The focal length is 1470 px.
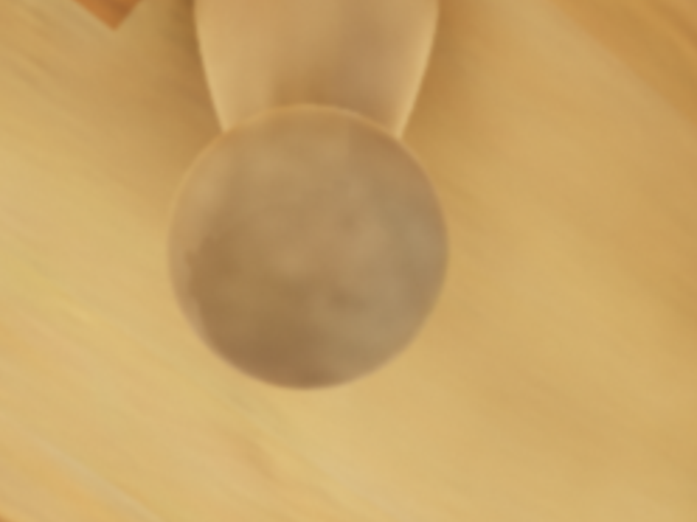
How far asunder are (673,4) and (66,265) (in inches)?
2.81

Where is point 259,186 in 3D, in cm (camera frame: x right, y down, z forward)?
(-0.6, -0.5, 9.6)

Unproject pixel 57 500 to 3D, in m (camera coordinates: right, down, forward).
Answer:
(-0.035, 0.029, 0.179)

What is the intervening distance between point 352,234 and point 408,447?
0.277 feet

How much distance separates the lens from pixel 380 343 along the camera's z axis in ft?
0.32

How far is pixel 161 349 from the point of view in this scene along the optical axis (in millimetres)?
169

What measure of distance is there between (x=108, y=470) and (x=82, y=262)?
0.03 meters

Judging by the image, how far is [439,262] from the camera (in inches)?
3.95

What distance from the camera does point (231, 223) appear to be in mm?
96

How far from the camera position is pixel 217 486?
178 mm

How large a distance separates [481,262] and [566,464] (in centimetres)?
3.0

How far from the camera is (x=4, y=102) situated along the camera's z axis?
0.15 metres

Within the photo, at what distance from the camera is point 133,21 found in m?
0.15

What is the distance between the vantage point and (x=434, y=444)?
0.576 feet

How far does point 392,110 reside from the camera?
0.12 meters

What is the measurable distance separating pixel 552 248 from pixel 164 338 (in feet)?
0.15

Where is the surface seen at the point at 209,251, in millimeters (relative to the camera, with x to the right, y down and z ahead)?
(-9, -1, 97)
